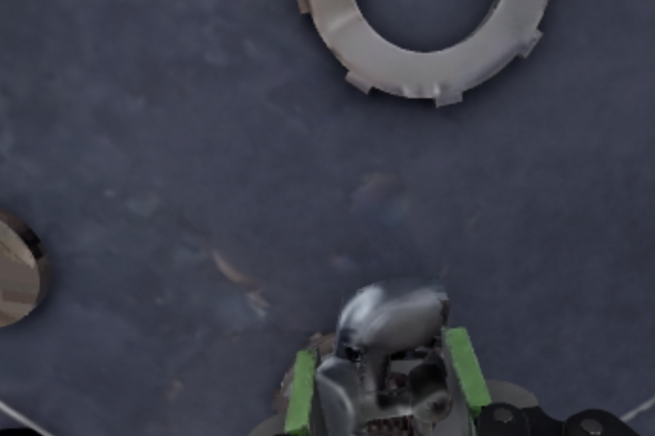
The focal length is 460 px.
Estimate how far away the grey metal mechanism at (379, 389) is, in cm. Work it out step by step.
Actual size ≈ 3.9 cm
Opposite edges: (319, 390), (447, 388)
Apparent size = √((447 − 319)² + (390 − 388)²) = 128 px
Distance from the camera = focal length × actual size ÷ apparent size = 460 × 3.9 ÷ 128 = 14.0 cm
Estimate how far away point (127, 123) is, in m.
0.21
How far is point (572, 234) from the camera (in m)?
0.23
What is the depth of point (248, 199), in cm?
21.9
